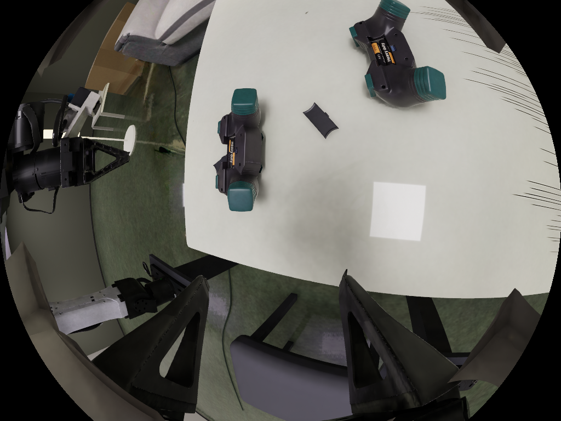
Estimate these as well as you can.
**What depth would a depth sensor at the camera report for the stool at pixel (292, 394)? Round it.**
14 inches.

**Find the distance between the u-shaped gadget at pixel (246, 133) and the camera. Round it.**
9 inches.

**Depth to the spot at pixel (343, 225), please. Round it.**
9 inches.

